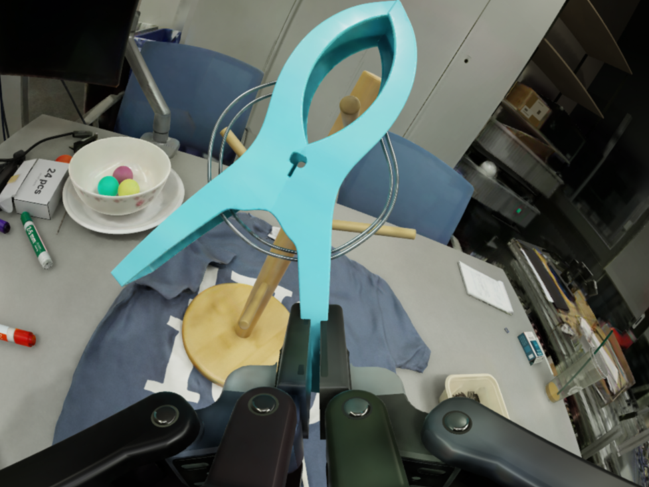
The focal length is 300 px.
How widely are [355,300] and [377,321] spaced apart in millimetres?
57

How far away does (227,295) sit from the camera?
16.08 inches

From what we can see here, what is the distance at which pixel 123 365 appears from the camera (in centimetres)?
28.0

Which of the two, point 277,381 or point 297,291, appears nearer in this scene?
point 277,381

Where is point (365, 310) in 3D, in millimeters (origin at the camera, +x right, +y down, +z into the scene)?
(73, 120, 528)

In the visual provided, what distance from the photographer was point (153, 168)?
1.569 ft

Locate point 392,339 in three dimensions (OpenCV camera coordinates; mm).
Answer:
(119, 166, 501)

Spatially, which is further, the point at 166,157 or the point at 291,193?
the point at 166,157

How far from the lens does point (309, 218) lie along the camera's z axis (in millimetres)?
78

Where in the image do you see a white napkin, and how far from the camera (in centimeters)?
(481, 288), 78.5 centimeters

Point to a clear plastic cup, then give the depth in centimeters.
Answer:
(568, 381), 53.5 centimeters

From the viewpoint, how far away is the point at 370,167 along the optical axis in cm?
102.3

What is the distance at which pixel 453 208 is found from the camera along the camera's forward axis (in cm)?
105.0

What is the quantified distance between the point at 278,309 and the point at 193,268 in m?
0.136

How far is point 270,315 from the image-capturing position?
1.370 ft

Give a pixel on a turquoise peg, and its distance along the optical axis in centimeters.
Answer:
(275, 183), 7.7 centimeters

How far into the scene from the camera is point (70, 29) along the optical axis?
282 millimetres

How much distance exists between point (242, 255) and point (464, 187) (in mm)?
876

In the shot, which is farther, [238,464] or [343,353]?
[343,353]

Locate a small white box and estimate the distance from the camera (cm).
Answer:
(41, 185), 33.8 cm

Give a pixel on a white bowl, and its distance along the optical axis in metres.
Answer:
(149, 180), 0.477 metres

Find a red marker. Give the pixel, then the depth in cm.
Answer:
(1, 332), 19.6 cm

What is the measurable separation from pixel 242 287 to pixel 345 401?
1.313 ft
